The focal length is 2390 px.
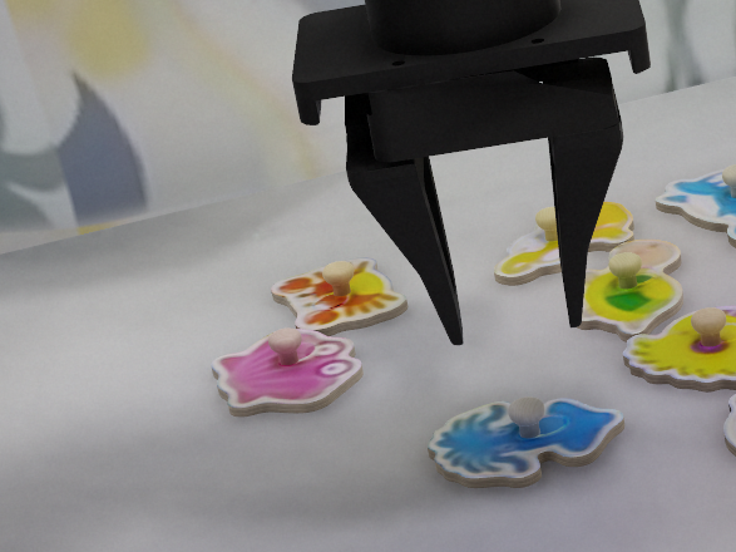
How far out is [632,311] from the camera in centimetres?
84.9

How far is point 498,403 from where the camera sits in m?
0.802

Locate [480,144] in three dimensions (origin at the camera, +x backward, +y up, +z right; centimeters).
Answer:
(-68.6, 3.8, 3.2)

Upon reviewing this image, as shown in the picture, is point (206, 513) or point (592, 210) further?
point (206, 513)

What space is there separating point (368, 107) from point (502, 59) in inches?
1.68

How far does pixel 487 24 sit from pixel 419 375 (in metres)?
0.195

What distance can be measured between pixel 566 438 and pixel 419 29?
160mm

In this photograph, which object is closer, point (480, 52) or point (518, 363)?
point (480, 52)

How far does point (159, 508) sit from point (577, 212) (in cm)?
18.1

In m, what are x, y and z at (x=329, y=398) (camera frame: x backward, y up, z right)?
(-0.832, -0.043, -0.014)

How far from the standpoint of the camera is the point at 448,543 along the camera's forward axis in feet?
2.396

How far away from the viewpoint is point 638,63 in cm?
67.7

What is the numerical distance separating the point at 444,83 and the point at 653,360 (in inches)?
6.82

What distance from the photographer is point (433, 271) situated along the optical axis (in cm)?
71.8

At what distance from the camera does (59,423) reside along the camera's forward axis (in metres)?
0.858

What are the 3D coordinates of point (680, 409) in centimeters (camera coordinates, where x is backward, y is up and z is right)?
(-78.3, -4.4, 10.3)

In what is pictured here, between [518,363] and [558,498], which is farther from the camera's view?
[518,363]

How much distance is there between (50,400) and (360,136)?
0.726ft

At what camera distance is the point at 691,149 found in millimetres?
990

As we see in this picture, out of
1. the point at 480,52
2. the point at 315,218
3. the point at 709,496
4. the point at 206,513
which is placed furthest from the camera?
the point at 315,218

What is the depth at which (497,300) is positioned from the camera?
88.7 centimetres

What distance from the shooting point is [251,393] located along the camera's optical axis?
2.766 ft

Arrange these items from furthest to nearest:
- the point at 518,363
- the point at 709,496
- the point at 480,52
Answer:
the point at 518,363
the point at 709,496
the point at 480,52
